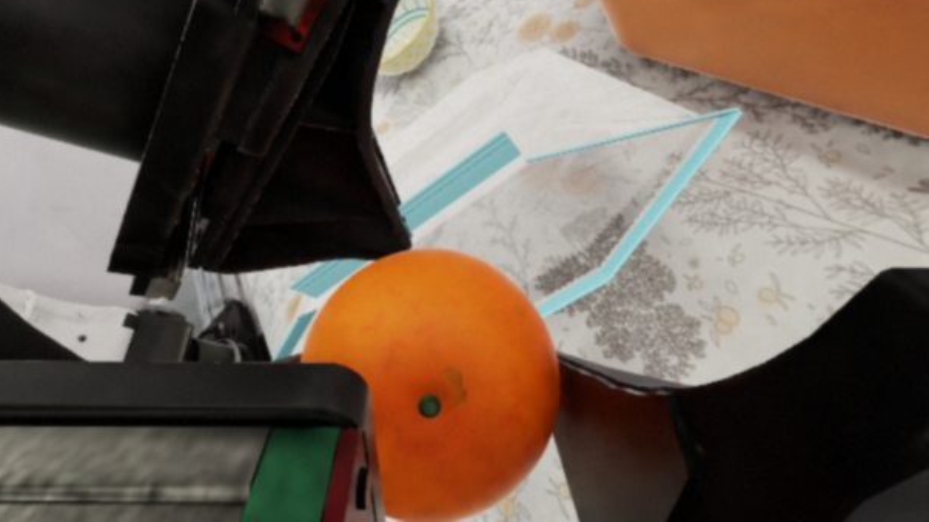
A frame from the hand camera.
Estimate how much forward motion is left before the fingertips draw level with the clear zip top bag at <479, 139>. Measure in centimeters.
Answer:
14 centimeters
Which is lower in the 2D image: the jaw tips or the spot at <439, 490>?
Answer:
the spot at <439, 490>
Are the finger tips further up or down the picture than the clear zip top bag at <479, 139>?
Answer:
down
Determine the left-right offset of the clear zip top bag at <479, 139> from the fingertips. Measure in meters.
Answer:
0.03 meters to the right
